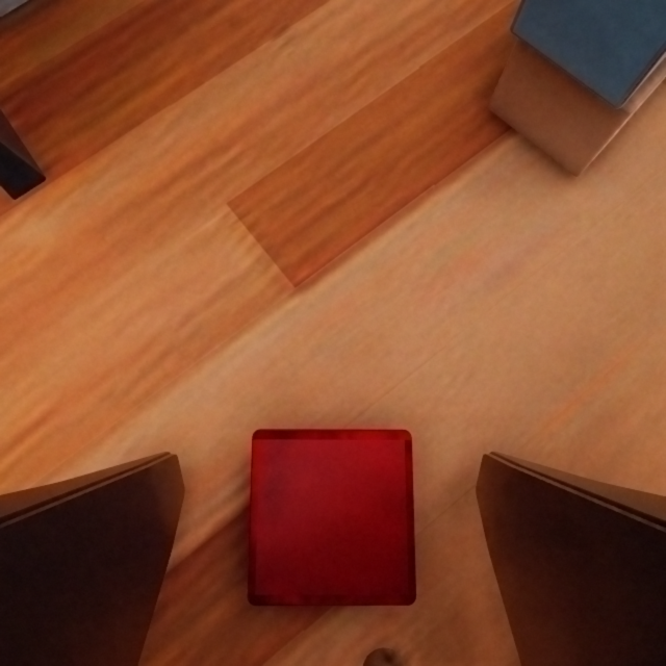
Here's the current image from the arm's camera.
### whats closer to the camera the surface at (420,382) or the red block at (300,490)
[A] the surface at (420,382) [B] the red block at (300,490)
[B] the red block at (300,490)

### the depth at the surface at (2,594)?
[A] 0.028 metres [B] 0.061 metres
[B] 0.061 metres

### How much more distant than the surface at (651,6) is the surface at (16,85)?
[A] 0.020 metres [B] 0.033 metres [C] 0.093 metres [D] 0.055 metres
[D] 0.055 metres

